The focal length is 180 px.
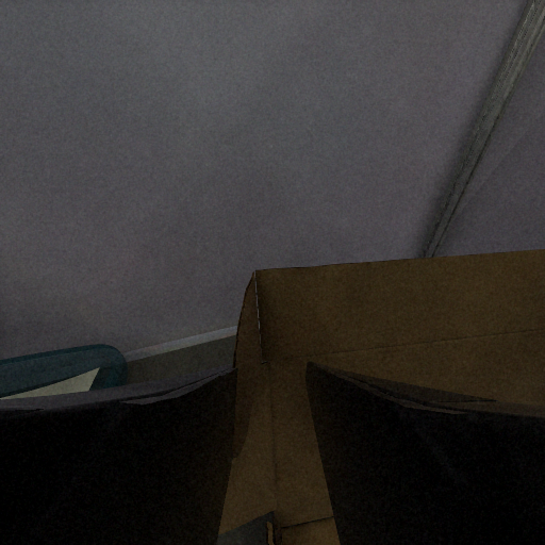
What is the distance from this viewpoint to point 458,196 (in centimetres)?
44.4

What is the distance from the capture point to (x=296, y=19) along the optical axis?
0.785 feet

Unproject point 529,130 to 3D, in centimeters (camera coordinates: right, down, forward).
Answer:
(50.8, -28.1, 34.7)

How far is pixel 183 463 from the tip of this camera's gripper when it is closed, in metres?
0.05

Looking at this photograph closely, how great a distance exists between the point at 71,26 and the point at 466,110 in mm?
665

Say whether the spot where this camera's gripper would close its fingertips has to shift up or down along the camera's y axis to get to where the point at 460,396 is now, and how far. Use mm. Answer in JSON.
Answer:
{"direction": "up", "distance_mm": 20}

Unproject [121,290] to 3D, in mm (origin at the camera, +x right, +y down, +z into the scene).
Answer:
(-288, 34, 337)

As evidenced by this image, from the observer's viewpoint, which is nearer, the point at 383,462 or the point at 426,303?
the point at 383,462

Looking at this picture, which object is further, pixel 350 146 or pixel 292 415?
pixel 350 146

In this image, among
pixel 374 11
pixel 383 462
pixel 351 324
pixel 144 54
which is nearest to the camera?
pixel 383 462

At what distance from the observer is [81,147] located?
23.5cm

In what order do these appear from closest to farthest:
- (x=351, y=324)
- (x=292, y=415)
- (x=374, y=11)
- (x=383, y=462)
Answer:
(x=383, y=462) → (x=351, y=324) → (x=292, y=415) → (x=374, y=11)

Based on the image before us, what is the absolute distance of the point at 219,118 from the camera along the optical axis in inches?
10.37

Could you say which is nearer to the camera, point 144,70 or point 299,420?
point 299,420

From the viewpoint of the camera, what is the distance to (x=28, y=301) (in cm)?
29.9

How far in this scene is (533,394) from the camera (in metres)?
0.15

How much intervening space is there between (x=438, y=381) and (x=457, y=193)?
0.54m

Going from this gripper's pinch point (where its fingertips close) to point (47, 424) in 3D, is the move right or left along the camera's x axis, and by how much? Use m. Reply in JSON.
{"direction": "left", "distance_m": 0.016}

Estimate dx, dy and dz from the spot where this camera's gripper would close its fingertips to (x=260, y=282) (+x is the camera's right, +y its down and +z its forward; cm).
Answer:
(-0.7, -3.3, 1.4)

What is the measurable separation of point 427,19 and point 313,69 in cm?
21.0

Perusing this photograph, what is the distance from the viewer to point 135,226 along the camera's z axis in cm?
29.5

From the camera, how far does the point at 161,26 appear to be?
209 mm

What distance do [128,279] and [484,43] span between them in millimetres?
794

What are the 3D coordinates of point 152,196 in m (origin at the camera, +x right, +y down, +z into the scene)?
(-0.193, -0.122, 0.283)

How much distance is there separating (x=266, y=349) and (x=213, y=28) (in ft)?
1.24

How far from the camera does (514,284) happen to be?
0.11m

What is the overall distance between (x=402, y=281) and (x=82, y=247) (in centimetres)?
42.9
